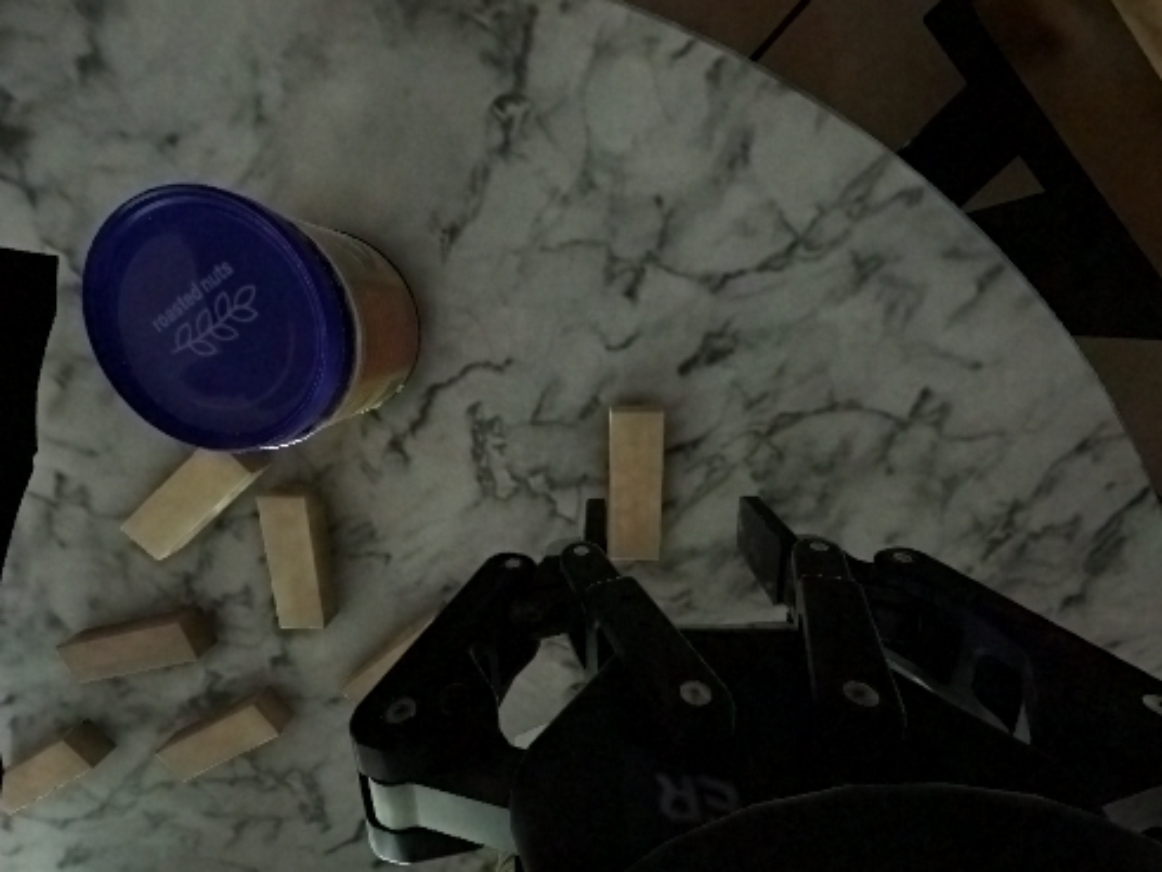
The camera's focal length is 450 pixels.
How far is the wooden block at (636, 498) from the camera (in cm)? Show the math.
True size ≈ 7.7 cm
Edge pixels: (636, 407), (636, 559)
Size in pixels = 559 - 407 = 152 px
Distance from the camera = focal length × true size / size in pixels = 450 × 7.7 / 152 = 22.8 cm
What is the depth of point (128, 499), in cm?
24.2
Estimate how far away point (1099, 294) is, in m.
0.380
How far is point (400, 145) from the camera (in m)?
0.196
